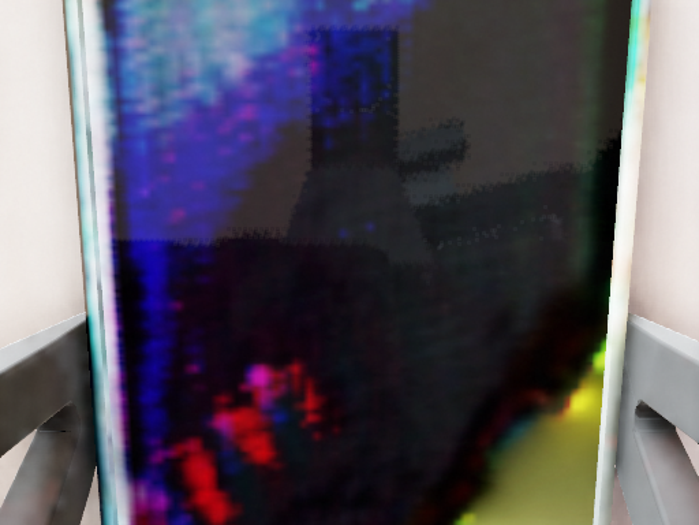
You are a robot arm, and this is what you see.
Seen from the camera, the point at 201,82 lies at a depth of nine centimetres.
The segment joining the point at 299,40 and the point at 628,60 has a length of four centimetres.
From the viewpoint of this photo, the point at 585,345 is ten centimetres away.
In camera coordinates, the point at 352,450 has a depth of ten centimetres.
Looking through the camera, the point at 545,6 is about nine centimetres away.
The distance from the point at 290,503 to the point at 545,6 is eight centimetres.
